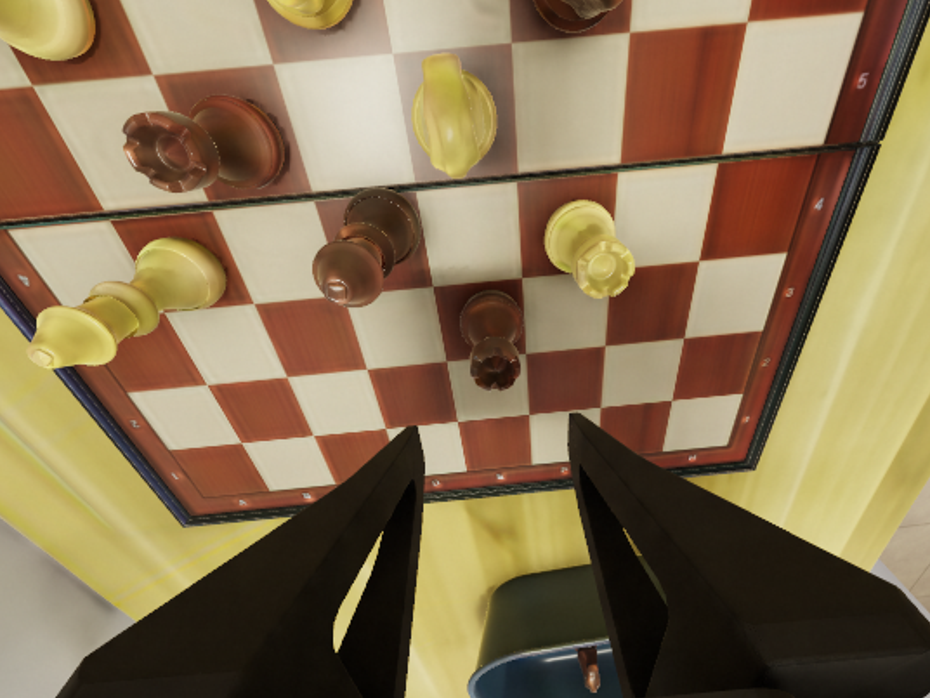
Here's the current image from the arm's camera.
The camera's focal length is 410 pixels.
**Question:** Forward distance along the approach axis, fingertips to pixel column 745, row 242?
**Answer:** 66 mm

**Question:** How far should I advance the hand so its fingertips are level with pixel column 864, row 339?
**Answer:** 94 mm

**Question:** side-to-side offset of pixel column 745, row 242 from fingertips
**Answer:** 99 mm right

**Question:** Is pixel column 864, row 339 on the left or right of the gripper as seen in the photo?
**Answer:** right

